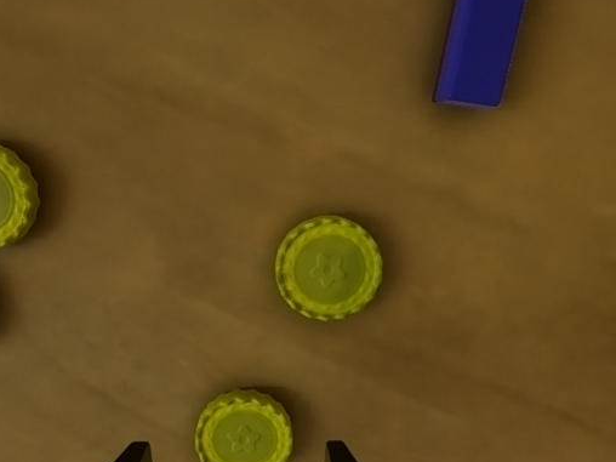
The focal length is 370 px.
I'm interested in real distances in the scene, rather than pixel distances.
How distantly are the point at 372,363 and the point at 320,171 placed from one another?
66 millimetres

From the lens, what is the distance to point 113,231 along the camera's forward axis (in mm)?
108

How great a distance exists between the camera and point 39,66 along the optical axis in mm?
95

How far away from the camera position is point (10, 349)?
11.2cm

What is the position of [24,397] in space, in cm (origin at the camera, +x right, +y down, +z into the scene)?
(-9.5, 5.6, 11.6)

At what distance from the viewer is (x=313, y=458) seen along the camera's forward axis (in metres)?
0.135

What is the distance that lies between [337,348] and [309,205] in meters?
0.049

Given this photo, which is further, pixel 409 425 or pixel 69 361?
pixel 409 425

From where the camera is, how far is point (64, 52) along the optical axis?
0.311 ft

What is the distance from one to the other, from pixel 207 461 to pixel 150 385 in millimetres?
32

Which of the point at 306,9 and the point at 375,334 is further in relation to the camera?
the point at 375,334

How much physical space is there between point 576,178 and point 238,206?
4.05 inches

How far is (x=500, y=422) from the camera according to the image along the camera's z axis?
0.140 meters

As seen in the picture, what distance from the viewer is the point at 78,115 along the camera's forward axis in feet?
0.325

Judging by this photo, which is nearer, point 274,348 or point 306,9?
point 306,9

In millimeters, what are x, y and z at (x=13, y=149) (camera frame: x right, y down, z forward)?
(-87, -24, 99)

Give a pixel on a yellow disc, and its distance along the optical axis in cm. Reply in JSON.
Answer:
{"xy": [235, 440], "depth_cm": 12.3}

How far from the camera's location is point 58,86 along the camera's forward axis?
0.317ft
